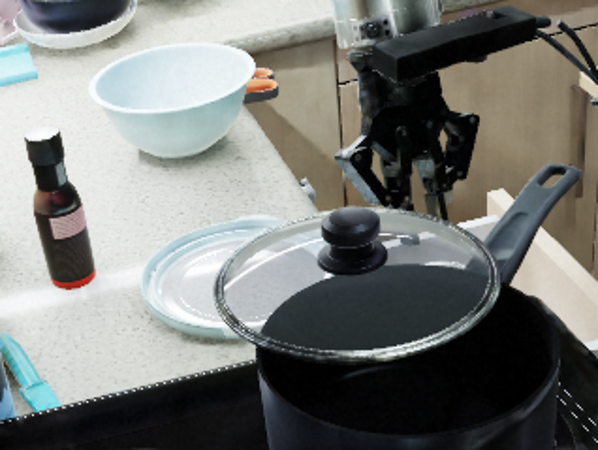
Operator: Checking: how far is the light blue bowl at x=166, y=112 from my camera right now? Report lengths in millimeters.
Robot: 1302 mm.
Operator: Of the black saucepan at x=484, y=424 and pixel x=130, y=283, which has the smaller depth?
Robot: The black saucepan at x=484, y=424.
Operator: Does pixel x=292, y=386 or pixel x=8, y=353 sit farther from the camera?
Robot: Pixel x=8, y=353.
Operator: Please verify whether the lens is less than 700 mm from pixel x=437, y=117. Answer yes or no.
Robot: No.
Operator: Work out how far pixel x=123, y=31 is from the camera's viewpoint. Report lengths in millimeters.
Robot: 1749 mm.
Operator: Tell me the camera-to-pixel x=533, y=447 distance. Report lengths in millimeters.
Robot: 763 mm.
